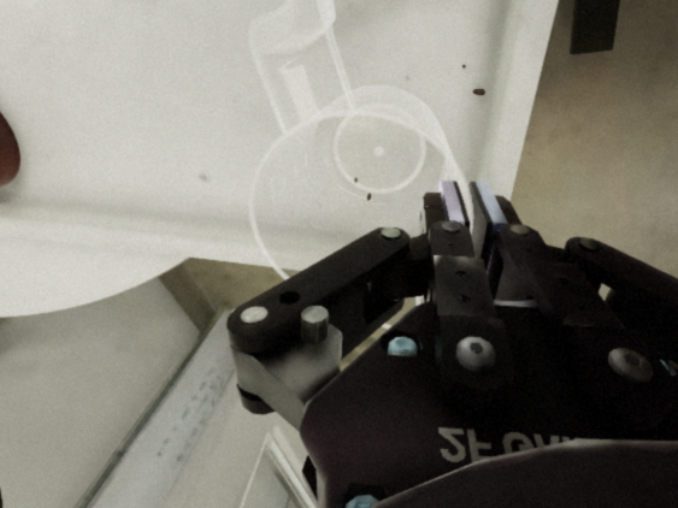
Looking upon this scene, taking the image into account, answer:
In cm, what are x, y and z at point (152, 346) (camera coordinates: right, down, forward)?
(-47.1, 23.2, 109.1)

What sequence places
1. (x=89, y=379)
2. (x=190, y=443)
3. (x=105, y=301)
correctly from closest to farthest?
1. (x=89, y=379)
2. (x=105, y=301)
3. (x=190, y=443)

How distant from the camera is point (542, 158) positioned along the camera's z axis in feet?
2.99

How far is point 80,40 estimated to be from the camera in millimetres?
225

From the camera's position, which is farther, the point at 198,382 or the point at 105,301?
the point at 198,382

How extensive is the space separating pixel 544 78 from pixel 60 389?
1157 millimetres

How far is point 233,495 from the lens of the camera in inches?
34.27

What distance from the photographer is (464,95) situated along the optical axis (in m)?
0.20

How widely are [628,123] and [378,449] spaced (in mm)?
1024

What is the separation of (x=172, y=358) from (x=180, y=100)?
3.399 ft

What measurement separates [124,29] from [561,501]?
0.858 feet

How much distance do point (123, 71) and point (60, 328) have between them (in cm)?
85.1

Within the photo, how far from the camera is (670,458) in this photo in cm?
3.6

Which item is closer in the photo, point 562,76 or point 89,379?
point 562,76

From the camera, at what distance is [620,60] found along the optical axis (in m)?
0.79

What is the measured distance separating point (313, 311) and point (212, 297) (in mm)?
1289

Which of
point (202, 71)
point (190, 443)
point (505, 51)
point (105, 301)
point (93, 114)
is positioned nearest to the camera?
point (505, 51)

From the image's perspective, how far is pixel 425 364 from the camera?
0.08m

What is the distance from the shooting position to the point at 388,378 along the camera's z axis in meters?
0.08

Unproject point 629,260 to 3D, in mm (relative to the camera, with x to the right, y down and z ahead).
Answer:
(78, 2, 109)

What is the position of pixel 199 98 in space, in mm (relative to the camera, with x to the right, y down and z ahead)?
(-76, -85, 229)

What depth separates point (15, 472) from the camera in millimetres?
765

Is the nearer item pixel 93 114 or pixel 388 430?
pixel 388 430
